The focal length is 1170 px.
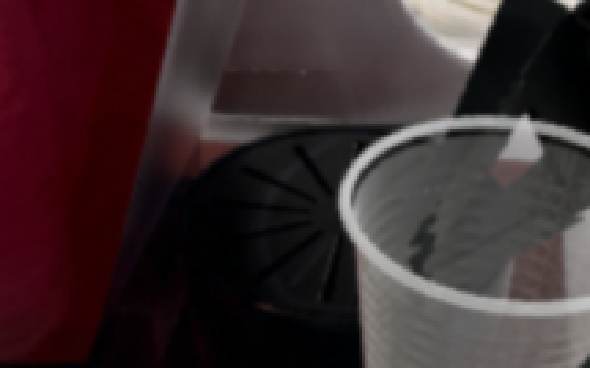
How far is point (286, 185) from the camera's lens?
0.375 metres

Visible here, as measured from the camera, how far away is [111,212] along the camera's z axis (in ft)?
0.966

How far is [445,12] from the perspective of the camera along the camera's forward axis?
506mm

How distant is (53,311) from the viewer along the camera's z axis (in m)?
0.316

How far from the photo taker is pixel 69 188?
0.290m

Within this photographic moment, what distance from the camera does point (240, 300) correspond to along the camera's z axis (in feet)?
1.072

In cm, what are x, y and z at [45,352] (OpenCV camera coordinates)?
(-7.1, 4.8, 32.8)

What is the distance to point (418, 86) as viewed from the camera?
479 mm

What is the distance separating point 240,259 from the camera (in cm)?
34.3

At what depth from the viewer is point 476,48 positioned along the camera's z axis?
1.620ft
